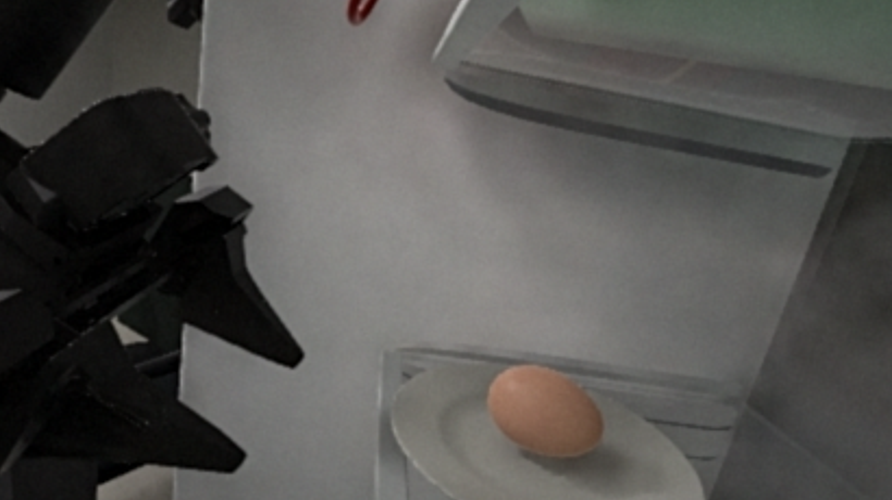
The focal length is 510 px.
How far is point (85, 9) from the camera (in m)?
0.200
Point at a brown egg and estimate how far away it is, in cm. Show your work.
Position in the image: (536, 414)
Edges: (491, 385), (600, 440)
Apparent size = sqrt((600 - 491)^2 + (440 - 385)^2) = 122 px
True size ≈ 5.8 cm
Depth = focal length * true size / apparent size = 510 * 5.8 / 122 = 24.2 cm
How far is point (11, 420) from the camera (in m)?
0.157
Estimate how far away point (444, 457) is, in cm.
23.5
